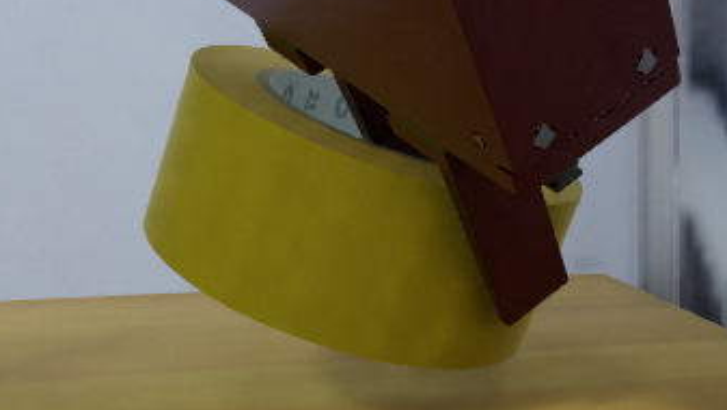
Estimate depth: the spot at (x=508, y=98). -> Roughly 22.6 cm.
Tell me the distance from the viewpoint to the spot at (x=268, y=39). -> Roughly 33.8 cm.
So is the spot at (x=464, y=74) further from the camera than 10 cm, would you say? (Y/N) -> Y.
Compute the depth of the spot at (x=341, y=162) in camera coordinates. -> Roughly 32.0 cm.
How far away does the spot at (x=456, y=180) sit from the point where this was shot? -> Roughly 30.2 cm.
What's the distance from my viewpoint to the spot at (x=318, y=292)? -> Roughly 32.9 cm.
How far back from the lens is the spot at (x=516, y=210)? -> Roughly 31.9 cm.
